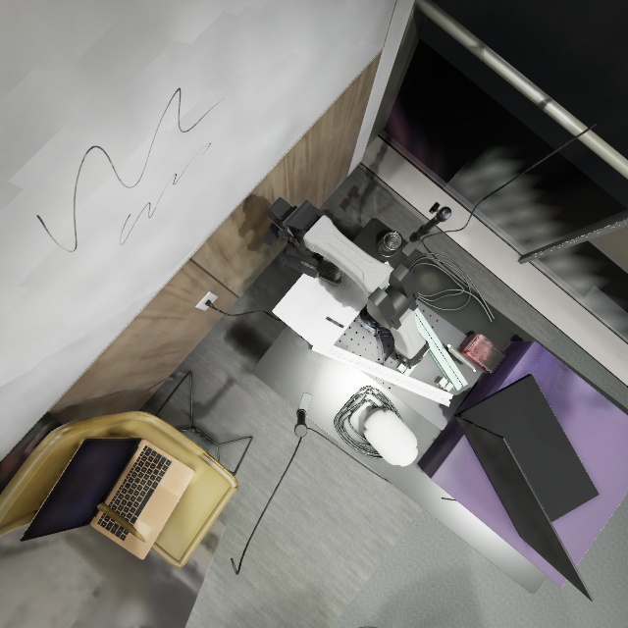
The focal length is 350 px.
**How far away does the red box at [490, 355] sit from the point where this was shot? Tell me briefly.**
39.5 in.

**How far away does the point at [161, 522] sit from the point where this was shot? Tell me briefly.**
43.5 in.

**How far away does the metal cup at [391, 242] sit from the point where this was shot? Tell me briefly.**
40.7 in.

